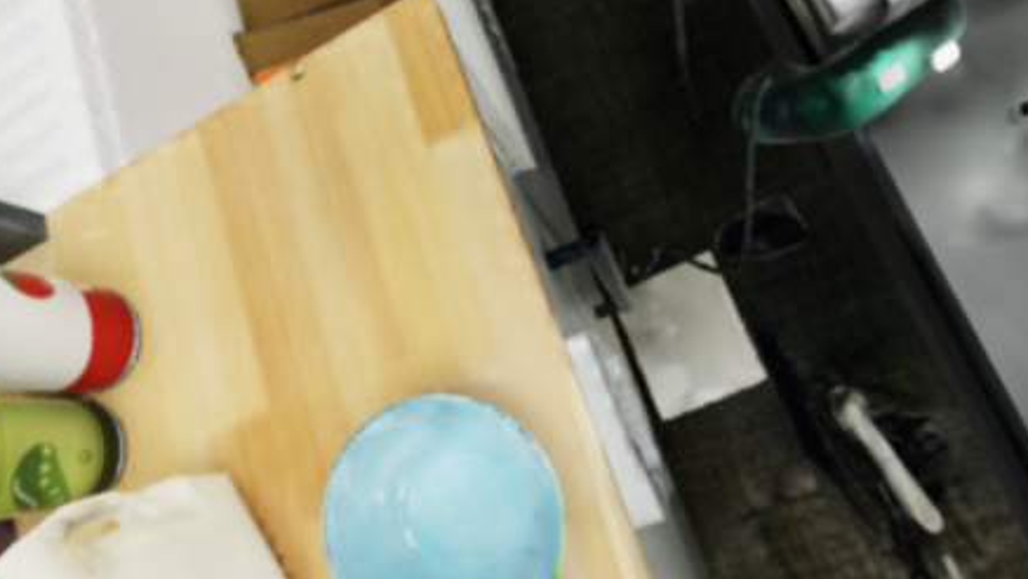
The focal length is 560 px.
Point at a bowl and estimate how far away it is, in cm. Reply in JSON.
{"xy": [471, 464], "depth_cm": 18.1}
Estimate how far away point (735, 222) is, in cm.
25.6
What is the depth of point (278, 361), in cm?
20.8
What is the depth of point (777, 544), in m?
0.666
